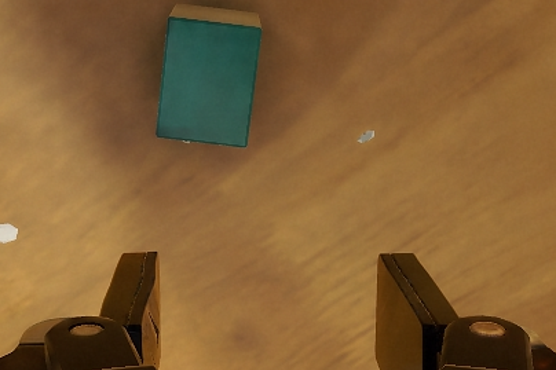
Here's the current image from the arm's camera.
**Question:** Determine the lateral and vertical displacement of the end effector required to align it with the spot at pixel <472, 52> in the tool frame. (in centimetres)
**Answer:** 6.3 to the right / 3.7 up

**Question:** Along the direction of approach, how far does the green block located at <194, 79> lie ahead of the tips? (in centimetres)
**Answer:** 6.2

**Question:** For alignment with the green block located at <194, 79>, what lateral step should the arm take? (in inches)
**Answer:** 0.6 to the left

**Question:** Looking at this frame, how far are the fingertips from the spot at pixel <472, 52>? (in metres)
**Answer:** 0.120

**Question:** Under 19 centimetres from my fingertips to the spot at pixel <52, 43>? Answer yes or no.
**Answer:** Yes

